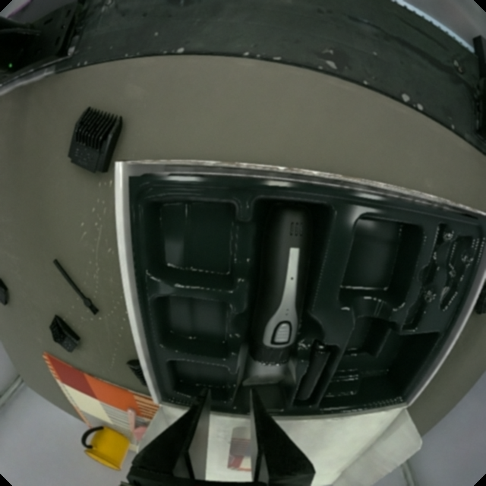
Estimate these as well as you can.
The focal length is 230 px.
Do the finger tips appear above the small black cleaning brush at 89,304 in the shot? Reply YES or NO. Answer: NO.
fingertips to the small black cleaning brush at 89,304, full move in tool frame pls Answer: The hand-frame displacement from the fingertips to the small black cleaning brush at 89,304 is 6.5 inches to the left, 1.9 inches up and 3.0 inches forward.
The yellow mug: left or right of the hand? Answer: Left for the yellow mug.
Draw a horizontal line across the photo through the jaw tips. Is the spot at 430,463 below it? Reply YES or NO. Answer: YES.
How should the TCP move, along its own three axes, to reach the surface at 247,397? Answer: In the end effector's own frame, reaching the surface at 247,397 takes a move of 0.5 inches to the right, 1.3 inches down and 2.1 inches forward.
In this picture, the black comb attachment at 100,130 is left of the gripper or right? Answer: Left for the black comb attachment at 100,130.
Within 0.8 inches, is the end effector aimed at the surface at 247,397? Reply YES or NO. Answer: NO.
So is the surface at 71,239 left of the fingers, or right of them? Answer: Left!
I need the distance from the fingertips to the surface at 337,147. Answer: That's about 8.0 inches.
